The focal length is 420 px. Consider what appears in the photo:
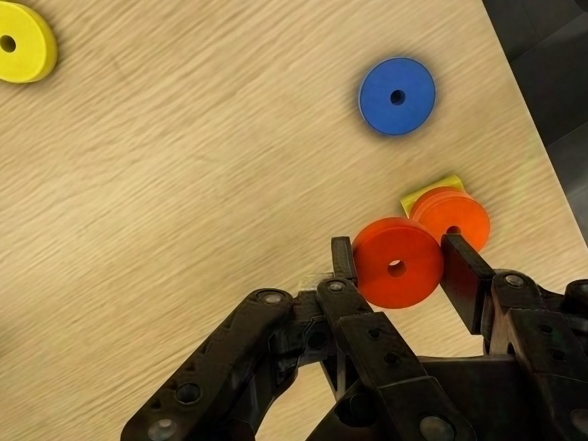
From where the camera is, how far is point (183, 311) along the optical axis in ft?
0.874

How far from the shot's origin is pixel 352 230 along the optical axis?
0.243m

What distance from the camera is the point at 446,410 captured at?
0.234ft

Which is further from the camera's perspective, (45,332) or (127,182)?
(45,332)

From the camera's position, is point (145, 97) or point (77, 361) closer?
point (145, 97)

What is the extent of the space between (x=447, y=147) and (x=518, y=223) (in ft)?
0.207

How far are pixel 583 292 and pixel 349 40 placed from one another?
0.152 m

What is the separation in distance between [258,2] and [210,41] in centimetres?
3.0

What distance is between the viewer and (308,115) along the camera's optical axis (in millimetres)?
220

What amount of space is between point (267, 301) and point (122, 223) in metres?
0.160

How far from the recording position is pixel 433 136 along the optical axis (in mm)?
222

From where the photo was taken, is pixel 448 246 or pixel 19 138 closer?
pixel 448 246

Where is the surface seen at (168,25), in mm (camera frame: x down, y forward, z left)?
(-95, 206, 61)

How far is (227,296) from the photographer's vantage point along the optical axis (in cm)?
26.1

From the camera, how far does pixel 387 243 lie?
0.157 m

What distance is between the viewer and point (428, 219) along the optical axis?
0.204 m

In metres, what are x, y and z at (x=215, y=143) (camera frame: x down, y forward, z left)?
(-0.042, 0.227, 0.042)
